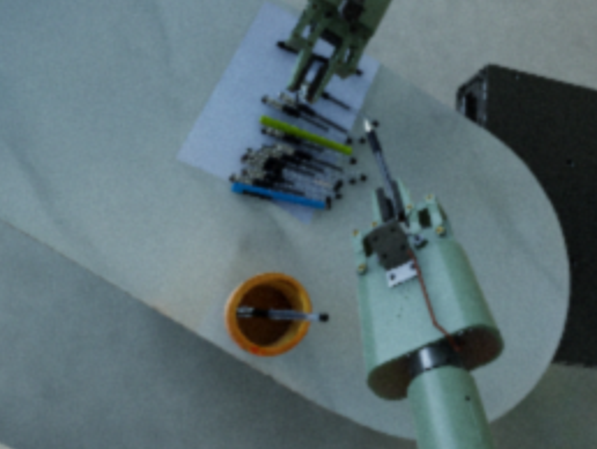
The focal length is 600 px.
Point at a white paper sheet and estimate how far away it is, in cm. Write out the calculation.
Position in the image: (251, 84)
Endpoints: (220, 78), (329, 140)
Size in pixels = sqrt((329 - 220)**2 + (140 - 78)**2) = 125 px
Physical size ~ 18.6 cm
Distance = focal length * physical size / size in pixels = 600 * 18.6 / 125 = 89.3 cm
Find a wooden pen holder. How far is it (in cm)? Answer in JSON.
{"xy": [258, 295], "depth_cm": 79.4}
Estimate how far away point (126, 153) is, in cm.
82.2
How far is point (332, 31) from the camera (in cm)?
73.9
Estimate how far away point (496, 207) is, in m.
0.96
